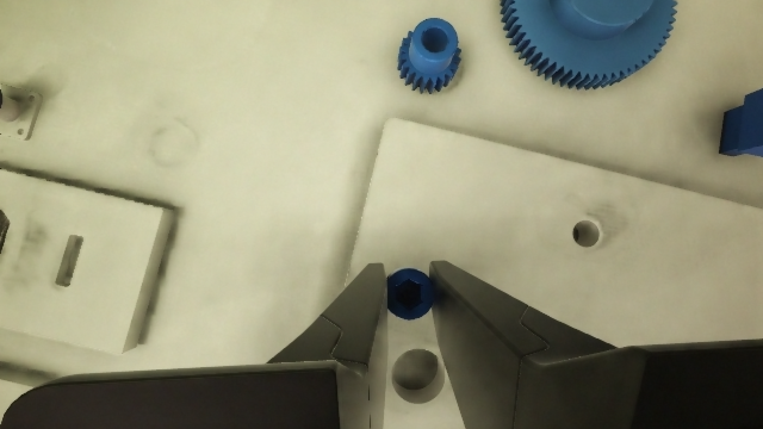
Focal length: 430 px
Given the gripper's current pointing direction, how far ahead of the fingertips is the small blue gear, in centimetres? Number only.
4.9
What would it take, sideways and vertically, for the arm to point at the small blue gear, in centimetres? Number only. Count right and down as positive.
(1.1, -5.4)
